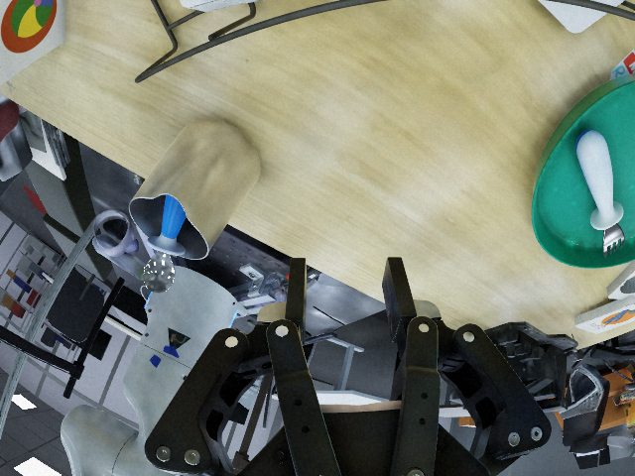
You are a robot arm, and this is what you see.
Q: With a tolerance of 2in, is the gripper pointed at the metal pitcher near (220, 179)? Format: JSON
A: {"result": false}
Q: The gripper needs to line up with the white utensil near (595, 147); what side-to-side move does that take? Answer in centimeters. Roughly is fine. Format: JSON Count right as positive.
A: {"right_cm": 15}
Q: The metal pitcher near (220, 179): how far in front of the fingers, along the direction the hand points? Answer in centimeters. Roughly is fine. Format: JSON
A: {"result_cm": 7}
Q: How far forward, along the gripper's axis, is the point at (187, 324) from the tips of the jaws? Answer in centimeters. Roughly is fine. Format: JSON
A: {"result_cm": 13}
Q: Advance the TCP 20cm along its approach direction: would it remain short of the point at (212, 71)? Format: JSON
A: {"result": false}
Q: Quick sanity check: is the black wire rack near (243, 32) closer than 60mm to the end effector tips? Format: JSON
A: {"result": false}
